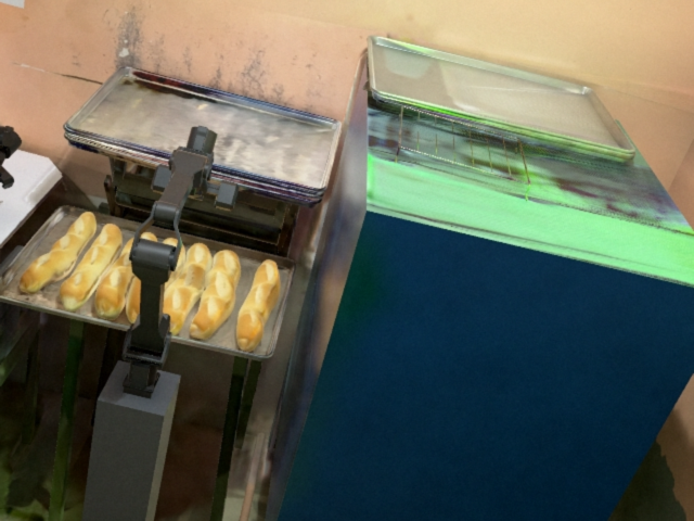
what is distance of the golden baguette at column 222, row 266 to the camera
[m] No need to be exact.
2.2 m
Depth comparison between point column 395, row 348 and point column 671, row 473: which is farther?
point column 671, row 473
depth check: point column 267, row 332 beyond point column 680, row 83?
no
